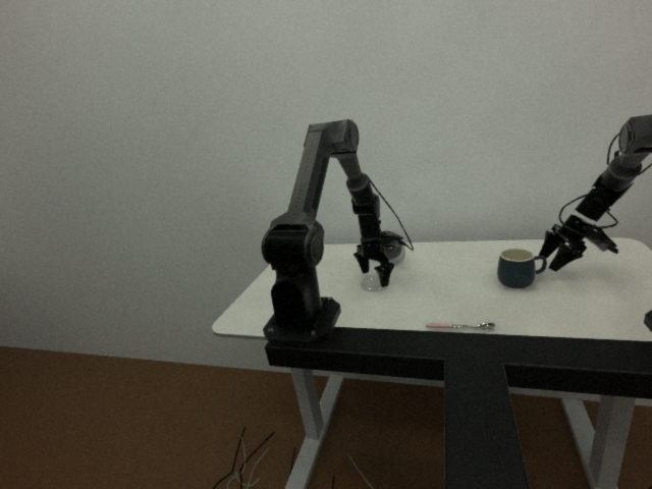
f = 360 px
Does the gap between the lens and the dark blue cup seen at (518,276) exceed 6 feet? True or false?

False.

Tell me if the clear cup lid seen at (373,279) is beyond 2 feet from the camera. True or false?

True.

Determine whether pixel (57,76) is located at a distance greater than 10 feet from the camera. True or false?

False.

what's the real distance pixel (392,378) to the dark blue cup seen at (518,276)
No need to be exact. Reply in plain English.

Straight line: 3 feet.

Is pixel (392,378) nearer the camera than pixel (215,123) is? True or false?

False.

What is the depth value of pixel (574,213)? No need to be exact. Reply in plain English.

Approximately 4 feet.

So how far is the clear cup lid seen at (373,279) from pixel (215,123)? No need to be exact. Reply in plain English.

Somewhere around 3 feet.

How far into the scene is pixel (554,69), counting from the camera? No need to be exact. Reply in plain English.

Looks like 4 feet.

